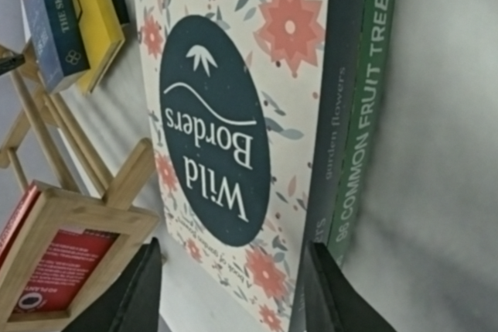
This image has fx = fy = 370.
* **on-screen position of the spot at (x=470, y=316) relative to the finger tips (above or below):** below
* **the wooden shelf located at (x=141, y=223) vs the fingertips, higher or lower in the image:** higher
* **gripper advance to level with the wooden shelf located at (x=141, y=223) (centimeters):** 20.4
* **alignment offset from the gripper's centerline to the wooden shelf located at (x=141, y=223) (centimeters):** 10.0 to the left, 8.8 down
